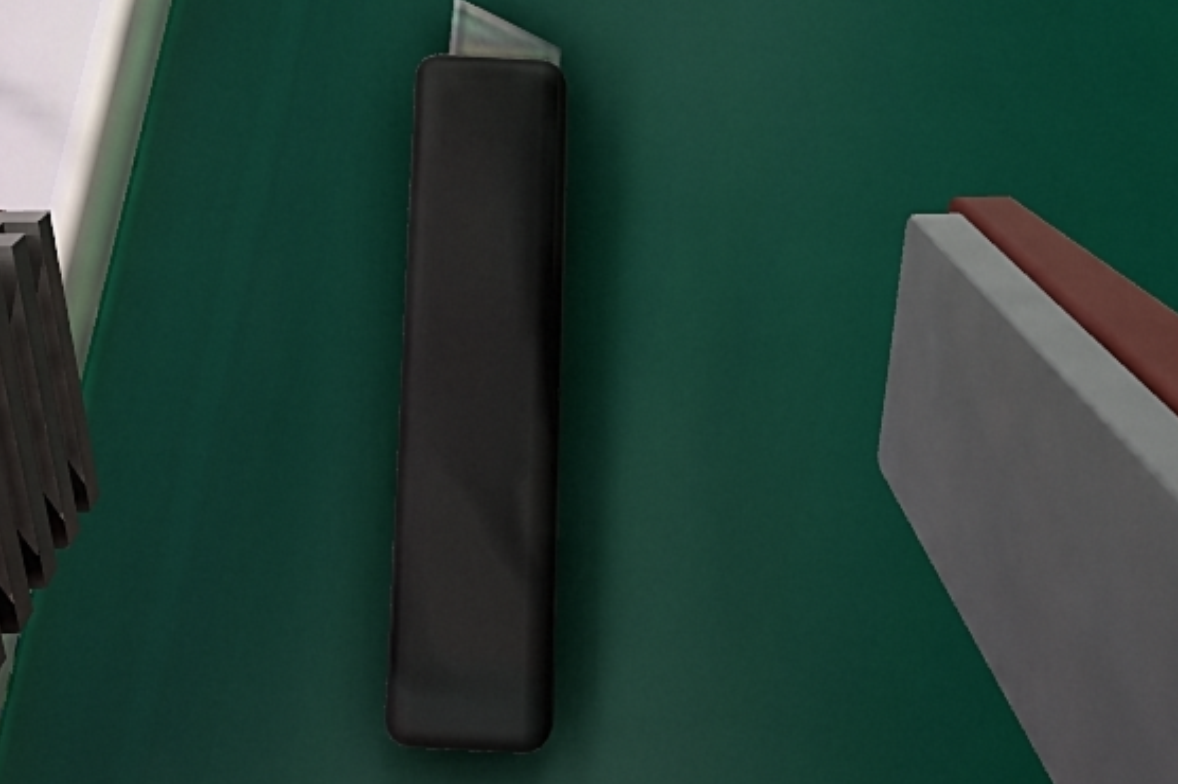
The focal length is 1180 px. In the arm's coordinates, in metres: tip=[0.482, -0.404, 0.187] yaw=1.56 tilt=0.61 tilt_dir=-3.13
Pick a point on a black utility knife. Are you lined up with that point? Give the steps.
Black utility knife: at (467, 333)
Where the gripper would land, going straight down: (510, 453)
Offset right in the picture ~ -0.005 m
Offset up in the picture ~ 0.017 m
Picture right, in the arm's axes = (cos(yaw), sin(yaw)) = (cos(1.56), sin(1.56)) = (0.011, 1.000)
Picture up, in the arm's axes = (-sin(yaw), cos(yaw)) = (-1.000, 0.011)
Move = offset right * picture right + offset up * picture up = -0.005 * (0.011, 1.000) + 0.017 * (-1.000, 0.011) = (-0.017, -0.005) m
New position = tip + move = (0.482, -0.404) + (-0.017, -0.005) = (0.465, -0.409) m
Length of the move = sqrt((-0.017)**2 + (-0.005)**2) = 0.018 m
Lined up (within 0.02 m)? 0.018 < 0.02, so yes
